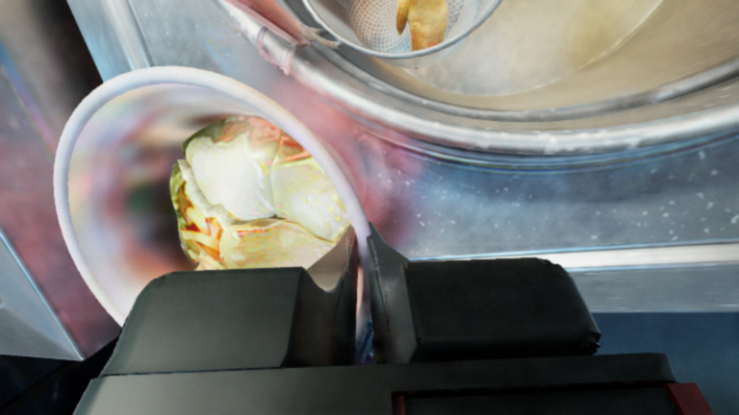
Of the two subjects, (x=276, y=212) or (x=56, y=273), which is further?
(x=56, y=273)

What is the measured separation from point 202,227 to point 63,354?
0.496 ft

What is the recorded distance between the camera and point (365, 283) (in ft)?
0.429

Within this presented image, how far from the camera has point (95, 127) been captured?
141mm

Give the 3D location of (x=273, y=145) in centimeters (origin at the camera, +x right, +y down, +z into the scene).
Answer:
(-4.8, -3.1, 15.5)

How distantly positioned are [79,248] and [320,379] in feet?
0.661

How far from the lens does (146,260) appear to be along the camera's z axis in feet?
0.623

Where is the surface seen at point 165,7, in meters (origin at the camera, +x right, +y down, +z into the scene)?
(-0.137, -0.135, 0.207)

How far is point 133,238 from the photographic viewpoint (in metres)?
0.184

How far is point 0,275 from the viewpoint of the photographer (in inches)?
7.65

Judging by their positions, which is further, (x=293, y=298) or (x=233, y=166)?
(x=233, y=166)

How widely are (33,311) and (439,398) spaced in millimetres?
287

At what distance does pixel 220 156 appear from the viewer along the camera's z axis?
163mm

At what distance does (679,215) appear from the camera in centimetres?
17.1

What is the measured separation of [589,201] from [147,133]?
24.6cm

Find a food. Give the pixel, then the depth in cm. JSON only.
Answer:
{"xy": [231, 144], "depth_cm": 16.0}

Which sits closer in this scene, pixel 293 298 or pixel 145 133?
pixel 293 298

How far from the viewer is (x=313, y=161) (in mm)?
162
